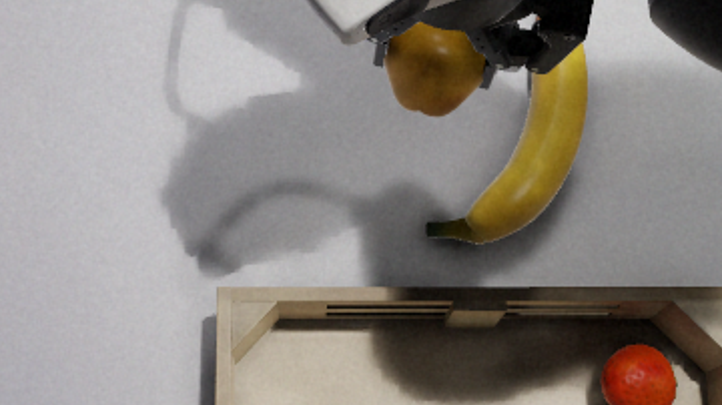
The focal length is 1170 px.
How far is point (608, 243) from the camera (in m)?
0.734
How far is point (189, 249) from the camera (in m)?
0.748
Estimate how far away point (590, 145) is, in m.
0.755
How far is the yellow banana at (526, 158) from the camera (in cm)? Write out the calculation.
Physical span ≈ 13.4 cm
Edges: (467, 242), (587, 72)
Apparent span = √((587 - 467)² + (242 - 72)²) = 208 px
Distance = focal length · physical span / apparent span = 1170 · 13.4 / 208 = 75.4 cm
